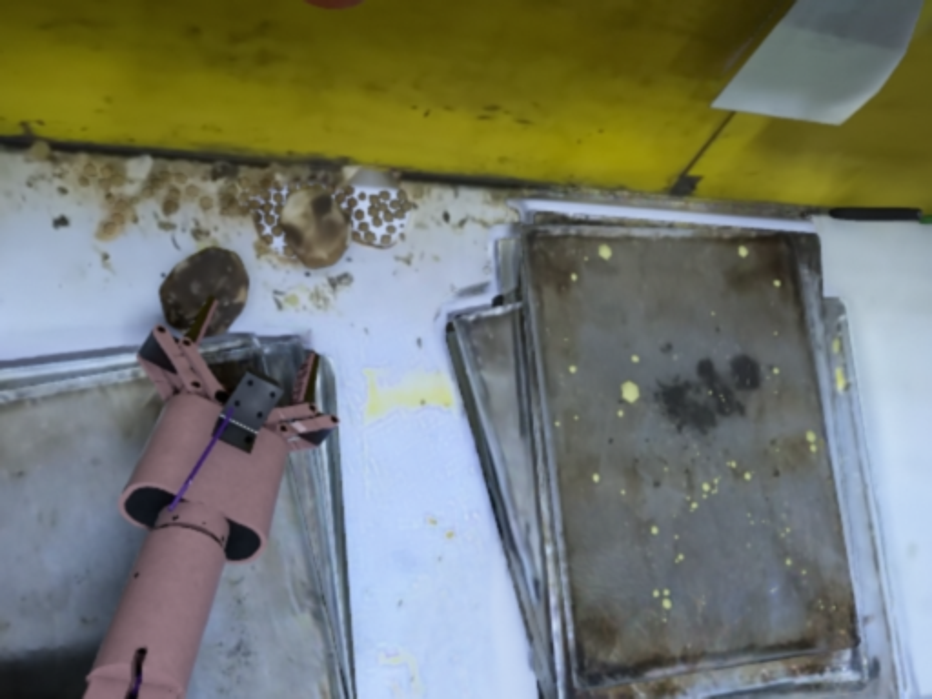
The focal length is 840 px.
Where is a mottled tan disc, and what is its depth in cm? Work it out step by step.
Pixel: (310, 217)
Edge pixels: (285, 198), (342, 254)
Size in the image = sqrt((342 - 285)^2 + (254 - 198)^2) = 80 px
True size ≈ 7.6 cm
Depth = focal length * true size / size in the image = 840 * 7.6 / 80 = 79.8 cm
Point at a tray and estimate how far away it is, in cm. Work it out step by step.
Pixel: (685, 439)
Edge pixels: (665, 227), (717, 669)
Size in the image = sqrt((717 - 665)^2 + (669 - 227)^2) = 445 px
True size ≈ 43.2 cm
Depth = focal length * true size / size in the image = 840 * 43.2 / 445 = 81.5 cm
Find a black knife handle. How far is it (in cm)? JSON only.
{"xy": [916, 212], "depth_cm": 90.7}
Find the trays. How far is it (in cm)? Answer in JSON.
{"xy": [474, 421], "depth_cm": 79.8}
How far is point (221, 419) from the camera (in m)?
0.54
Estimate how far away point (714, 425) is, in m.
0.83
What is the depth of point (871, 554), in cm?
88.0
